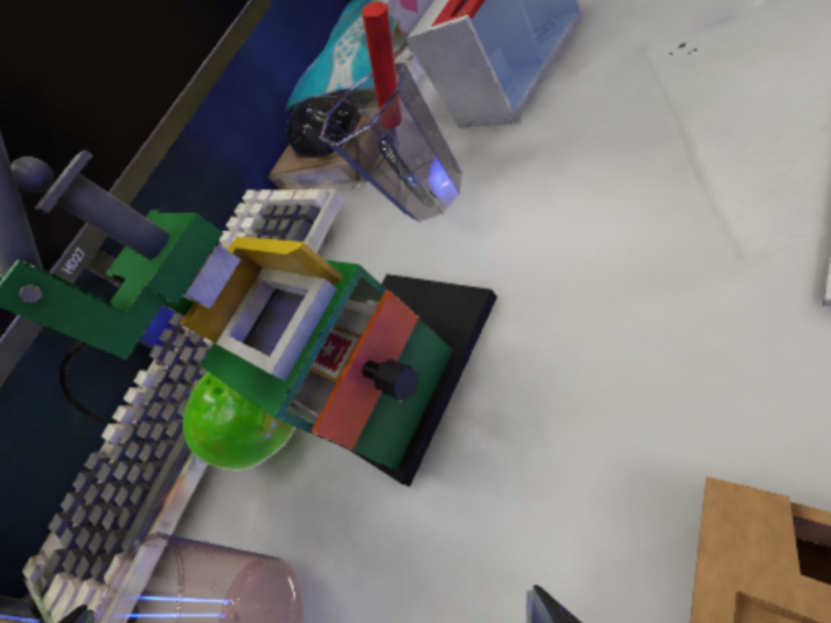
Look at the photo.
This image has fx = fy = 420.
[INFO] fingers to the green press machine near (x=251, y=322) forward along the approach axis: 163 mm
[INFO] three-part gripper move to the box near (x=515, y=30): Right: 139 mm / up: 228 mm / forward: 287 mm
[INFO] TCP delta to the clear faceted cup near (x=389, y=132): Right: 37 mm / up: 143 mm / forward: 240 mm
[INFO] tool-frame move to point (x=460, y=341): Right: 78 mm / up: 6 mm / forward: 184 mm
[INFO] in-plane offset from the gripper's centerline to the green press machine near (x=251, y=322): Left: 48 mm / up: 26 mm
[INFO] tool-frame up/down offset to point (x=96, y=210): Up: 85 mm
